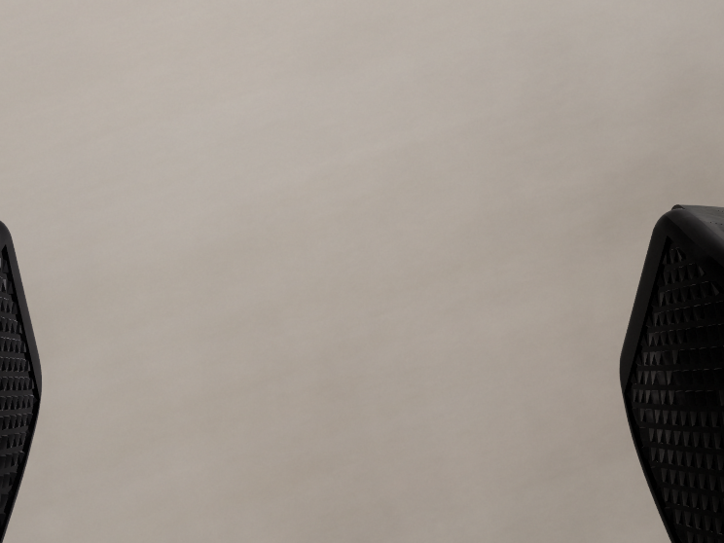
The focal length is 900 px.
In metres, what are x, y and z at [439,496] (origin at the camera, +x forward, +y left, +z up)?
(0.223, -0.018, -0.055)

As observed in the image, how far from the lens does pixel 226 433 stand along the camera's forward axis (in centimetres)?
21.9

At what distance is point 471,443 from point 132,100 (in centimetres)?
12.0

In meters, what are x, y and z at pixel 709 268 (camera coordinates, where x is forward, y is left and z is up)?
(0.073, -0.027, 0.000)

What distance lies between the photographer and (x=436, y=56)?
227mm

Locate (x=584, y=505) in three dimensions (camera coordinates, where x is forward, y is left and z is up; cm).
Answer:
(22.6, -5.3, -5.7)

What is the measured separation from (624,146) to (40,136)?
5.78 inches

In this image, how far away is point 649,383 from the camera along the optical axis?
0.283ft

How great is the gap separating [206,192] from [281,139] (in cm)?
2.3

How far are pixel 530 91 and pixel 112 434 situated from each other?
13.5 centimetres

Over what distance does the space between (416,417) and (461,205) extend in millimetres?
54

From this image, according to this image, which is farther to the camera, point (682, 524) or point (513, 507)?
point (513, 507)

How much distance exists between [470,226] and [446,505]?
0.068 meters

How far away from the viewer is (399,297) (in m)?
0.224

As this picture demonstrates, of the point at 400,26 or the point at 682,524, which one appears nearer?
the point at 682,524

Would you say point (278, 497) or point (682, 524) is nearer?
point (682, 524)

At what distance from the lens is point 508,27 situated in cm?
22.9

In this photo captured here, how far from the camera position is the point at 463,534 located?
0.223 meters

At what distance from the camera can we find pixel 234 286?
0.221 metres

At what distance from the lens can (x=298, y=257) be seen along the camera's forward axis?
0.222 m

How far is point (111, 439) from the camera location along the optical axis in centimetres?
21.7
